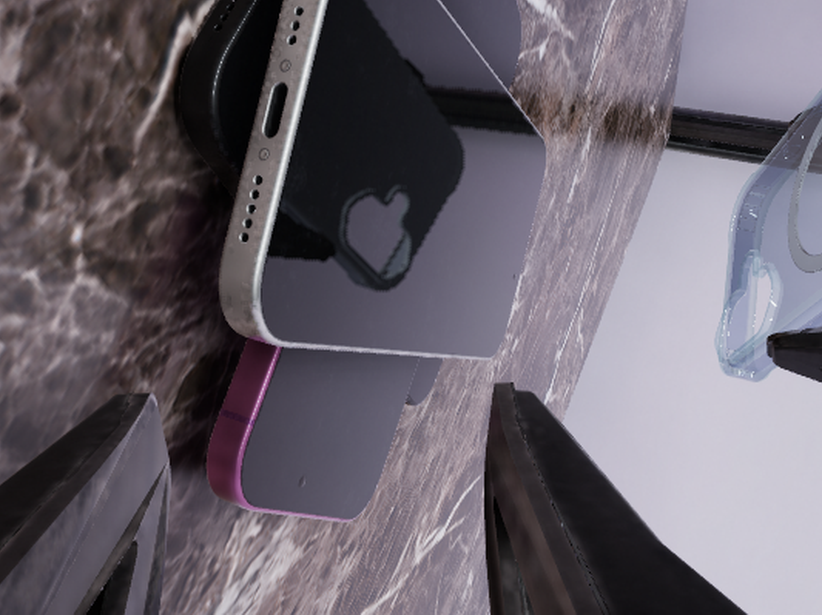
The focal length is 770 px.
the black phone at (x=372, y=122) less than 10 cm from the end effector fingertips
Yes
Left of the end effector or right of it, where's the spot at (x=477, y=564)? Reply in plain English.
Right for the spot at (x=477, y=564).
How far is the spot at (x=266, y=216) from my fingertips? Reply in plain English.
Around 3.6 cm to the spot at (x=266, y=216).
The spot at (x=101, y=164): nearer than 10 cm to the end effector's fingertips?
Yes
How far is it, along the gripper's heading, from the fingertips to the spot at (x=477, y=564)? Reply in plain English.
18.9 cm.
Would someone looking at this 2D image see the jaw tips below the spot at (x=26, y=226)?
Yes.
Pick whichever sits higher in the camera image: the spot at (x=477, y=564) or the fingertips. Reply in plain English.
In the camera image, the fingertips appear higher than the spot at (x=477, y=564).
